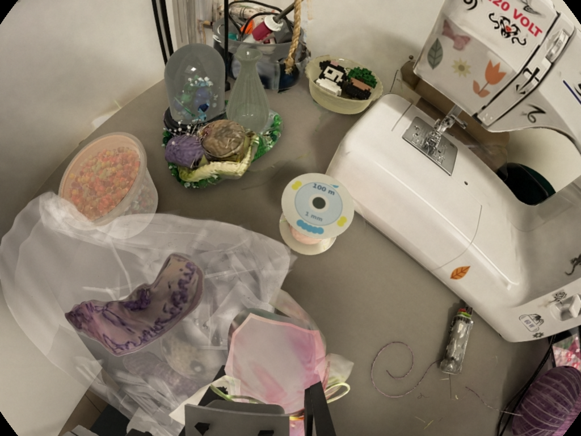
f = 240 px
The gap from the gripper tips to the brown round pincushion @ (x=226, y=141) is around 8.8 in.
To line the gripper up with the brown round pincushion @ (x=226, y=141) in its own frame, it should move 2.1 in to the left and 7.8 in up.
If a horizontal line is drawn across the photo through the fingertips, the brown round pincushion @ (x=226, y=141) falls above it.
